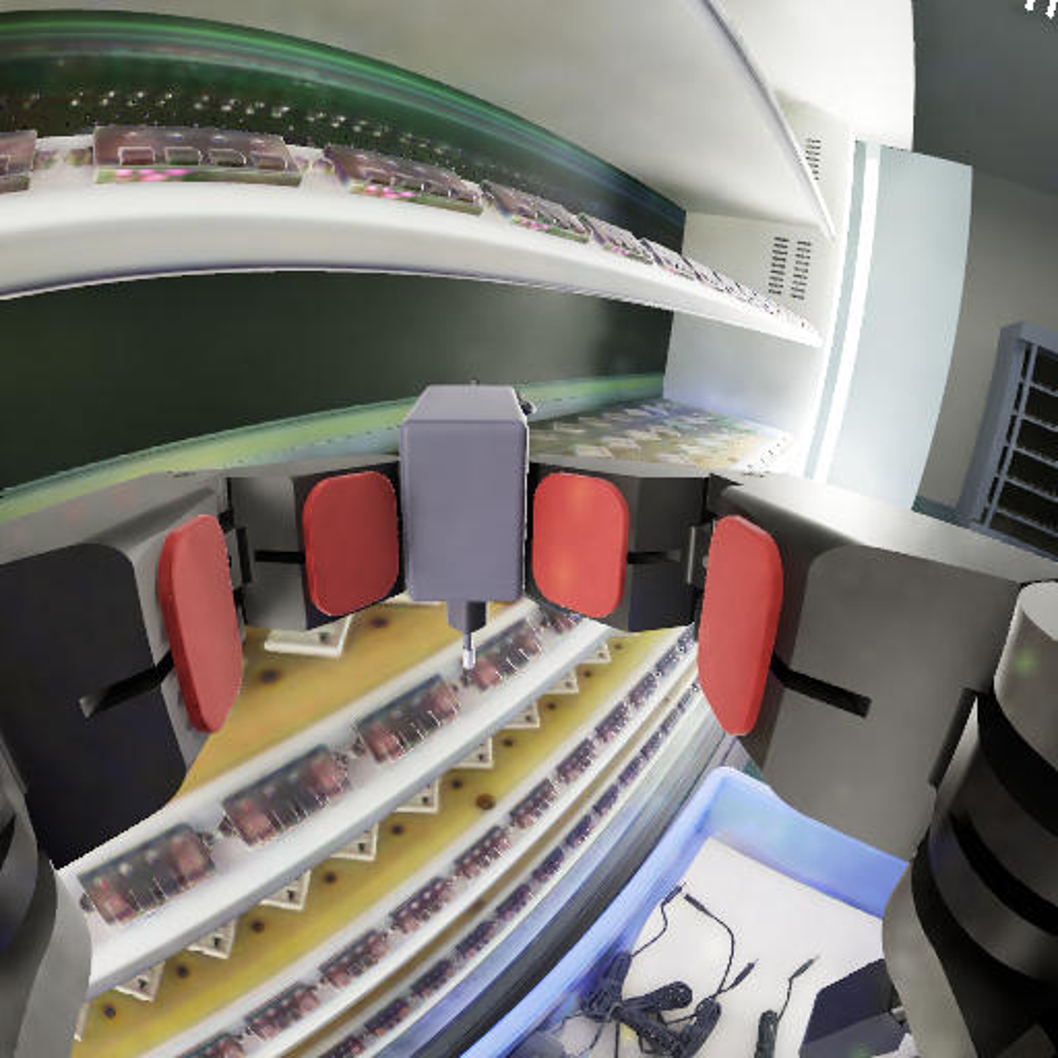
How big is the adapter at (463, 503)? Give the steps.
True size ≈ 9.3 cm
Edges: (463, 386), (463, 664)
Apparent size = 664 - 386 = 278 px
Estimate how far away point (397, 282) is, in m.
0.516
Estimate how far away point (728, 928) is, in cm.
41.3
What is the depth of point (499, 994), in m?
0.520
